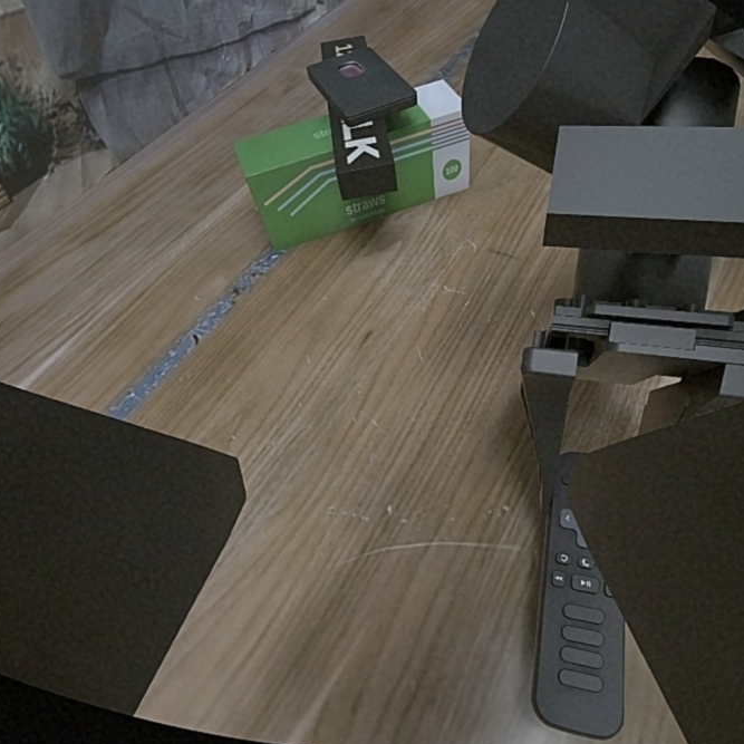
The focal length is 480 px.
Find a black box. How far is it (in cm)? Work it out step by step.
Location: (370, 157)
Edges: (333, 152), (390, 143)
Span in the image = √((390 - 333)² + (152 - 143)²) = 58 px
True span ≈ 4.3 cm
Depth = focal length × true span / span in the image = 480 × 4.3 / 58 = 35.6 cm
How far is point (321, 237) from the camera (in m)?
0.46
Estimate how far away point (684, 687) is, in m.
0.07
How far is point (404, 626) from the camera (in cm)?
27.2
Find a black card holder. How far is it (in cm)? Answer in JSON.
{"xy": [346, 84], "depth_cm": 39.0}
